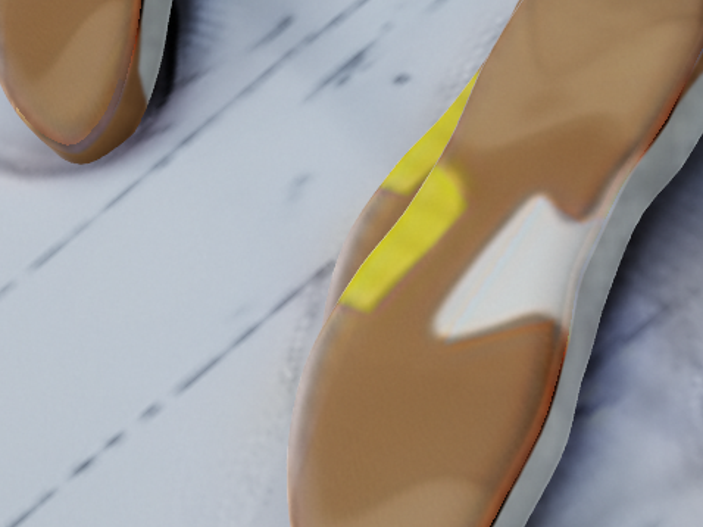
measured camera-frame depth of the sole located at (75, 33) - 95.9 centimeters
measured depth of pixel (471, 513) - 67.7 centimeters
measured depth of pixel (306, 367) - 72.6 centimeters
